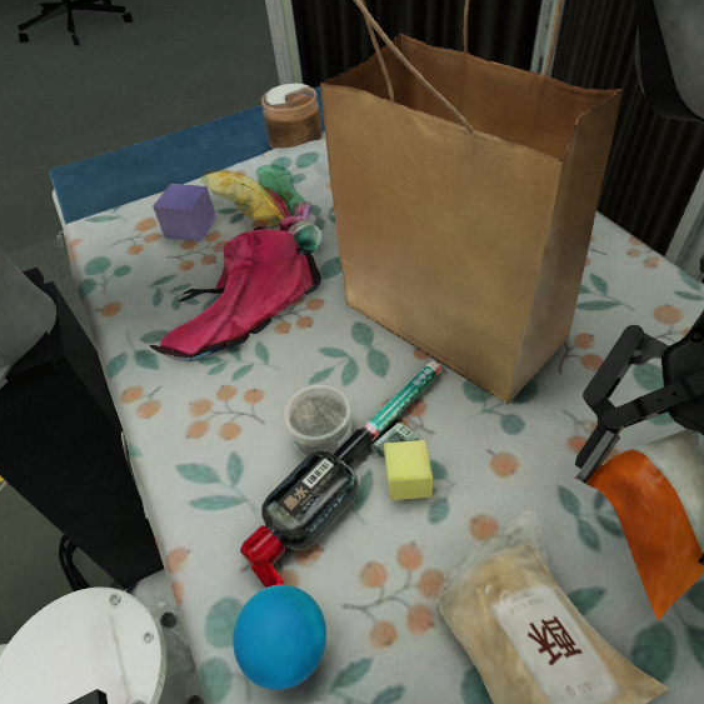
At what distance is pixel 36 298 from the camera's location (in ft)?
2.062

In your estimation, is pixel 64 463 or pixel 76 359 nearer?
pixel 76 359

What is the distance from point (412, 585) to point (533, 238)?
10.64 inches

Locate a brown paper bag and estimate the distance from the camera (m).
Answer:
(473,189), 0.405 m

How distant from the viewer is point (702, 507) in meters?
0.354

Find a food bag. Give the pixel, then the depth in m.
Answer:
(544,665), 0.356 m

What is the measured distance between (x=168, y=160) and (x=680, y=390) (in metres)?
0.778

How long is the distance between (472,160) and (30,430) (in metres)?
0.580

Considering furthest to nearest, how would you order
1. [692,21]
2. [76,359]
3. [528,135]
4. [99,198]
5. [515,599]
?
[99,198], [76,359], [528,135], [515,599], [692,21]

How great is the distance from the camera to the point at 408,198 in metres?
0.454

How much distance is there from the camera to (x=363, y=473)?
0.502m

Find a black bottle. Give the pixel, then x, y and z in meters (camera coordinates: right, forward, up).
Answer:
(316, 502), at (-0.027, 0.455, -0.118)

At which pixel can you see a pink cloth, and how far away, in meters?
(280, 266), 0.647 meters

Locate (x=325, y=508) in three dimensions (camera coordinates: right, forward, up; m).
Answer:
(-0.020, 0.453, -0.122)

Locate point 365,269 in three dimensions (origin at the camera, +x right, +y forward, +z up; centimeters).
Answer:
(1.4, 56.2, 8.1)

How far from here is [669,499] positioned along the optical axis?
34.3 centimetres

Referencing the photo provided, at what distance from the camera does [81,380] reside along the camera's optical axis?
655 mm

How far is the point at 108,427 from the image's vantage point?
0.723m

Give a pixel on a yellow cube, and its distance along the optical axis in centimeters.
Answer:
(402, 480), 45.7 centimeters

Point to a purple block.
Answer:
[181, 218]

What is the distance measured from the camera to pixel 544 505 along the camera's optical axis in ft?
1.541

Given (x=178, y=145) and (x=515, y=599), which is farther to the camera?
(x=178, y=145)

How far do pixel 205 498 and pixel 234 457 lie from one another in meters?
0.044
